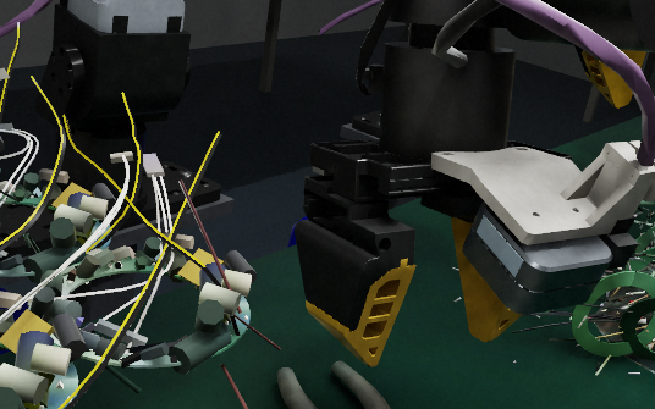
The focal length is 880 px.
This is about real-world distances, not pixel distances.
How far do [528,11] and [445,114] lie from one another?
0.11m

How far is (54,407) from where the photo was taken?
0.735ft

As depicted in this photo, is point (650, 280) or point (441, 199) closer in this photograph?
point (441, 199)

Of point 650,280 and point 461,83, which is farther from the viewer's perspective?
point 650,280

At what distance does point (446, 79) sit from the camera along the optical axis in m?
0.36

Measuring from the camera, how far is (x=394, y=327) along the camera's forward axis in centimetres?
59.1

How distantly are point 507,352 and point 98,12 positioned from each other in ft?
1.12

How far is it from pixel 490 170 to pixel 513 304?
0.174 feet

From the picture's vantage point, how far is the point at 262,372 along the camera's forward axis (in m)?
0.52

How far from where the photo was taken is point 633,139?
1134 millimetres

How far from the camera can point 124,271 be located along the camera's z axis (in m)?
0.30

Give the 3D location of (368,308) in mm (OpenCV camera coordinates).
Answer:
(17, 44, 370)

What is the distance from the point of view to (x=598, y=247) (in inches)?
12.91

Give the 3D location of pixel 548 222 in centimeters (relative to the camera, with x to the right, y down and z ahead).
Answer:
(8.0, 0.7, 31.8)

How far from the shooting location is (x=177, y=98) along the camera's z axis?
617 millimetres

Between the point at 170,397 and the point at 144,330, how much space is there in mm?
71

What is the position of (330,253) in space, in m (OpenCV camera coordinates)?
(0.001, 0.021, 0.376)

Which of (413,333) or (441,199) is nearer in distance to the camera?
(441,199)

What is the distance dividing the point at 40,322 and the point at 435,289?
1.442ft

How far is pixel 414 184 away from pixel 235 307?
0.12m

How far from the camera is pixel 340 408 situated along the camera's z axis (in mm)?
497
